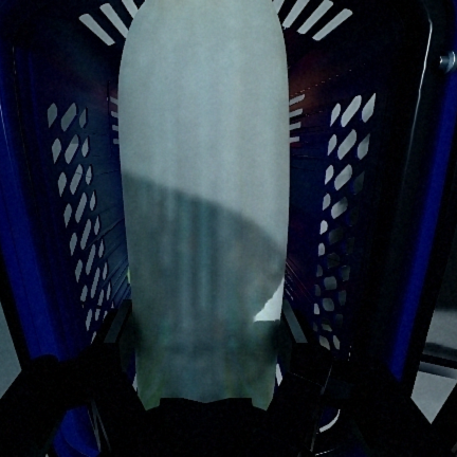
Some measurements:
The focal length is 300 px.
how far forward must the claw go to be level with the blue basket at [400, 272]
In centimeters, please.

6.4 cm

Sideways adjustment for the blue basket at [400, 272], in centimeters?

right by 15.1 cm

